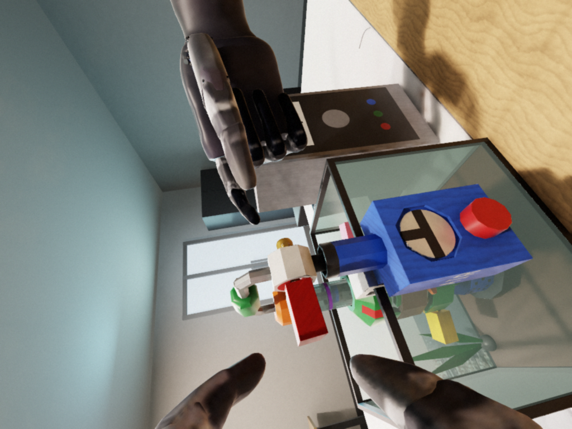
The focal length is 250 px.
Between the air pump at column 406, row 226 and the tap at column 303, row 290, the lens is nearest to the tap.
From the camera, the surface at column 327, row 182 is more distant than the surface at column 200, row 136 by 3.6 cm.
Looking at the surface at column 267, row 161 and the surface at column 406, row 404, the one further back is the surface at column 267, row 161.
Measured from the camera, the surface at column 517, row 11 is 20.1 cm away.
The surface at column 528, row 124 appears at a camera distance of 20.6 cm.
